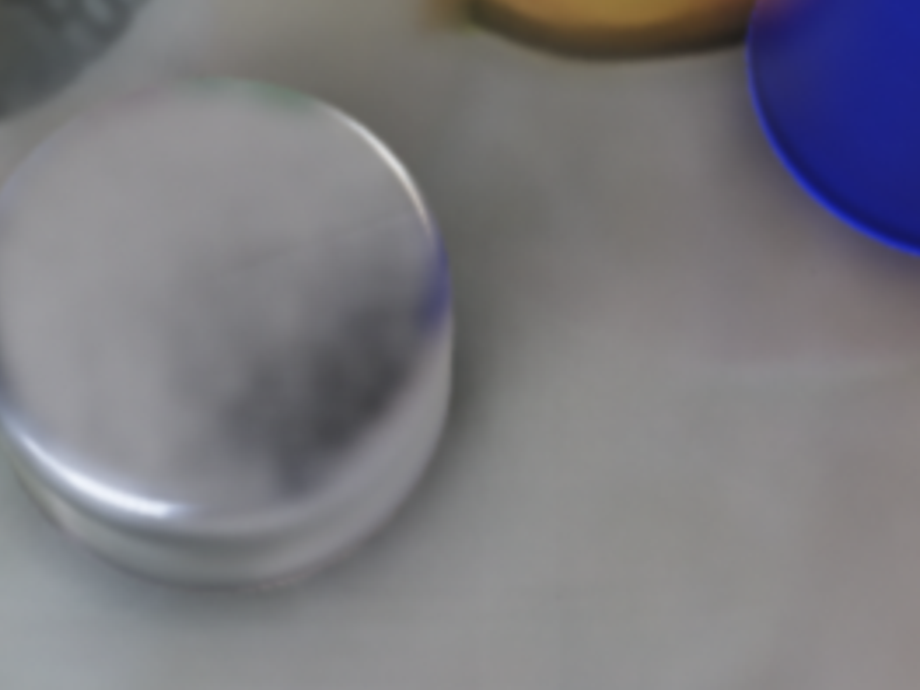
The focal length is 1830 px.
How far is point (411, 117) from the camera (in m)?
0.305
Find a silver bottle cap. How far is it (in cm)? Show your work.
Position in the image: (197, 253)
Endpoints: (208, 77), (208, 591)
Apparent size = 591 - 77 = 514 px
Actual size ≈ 7.4 cm
Distance from the camera = focal length × actual size / apparent size = 1830 × 7.4 / 514 = 26.3 cm
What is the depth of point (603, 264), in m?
0.297
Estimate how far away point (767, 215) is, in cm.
30.2
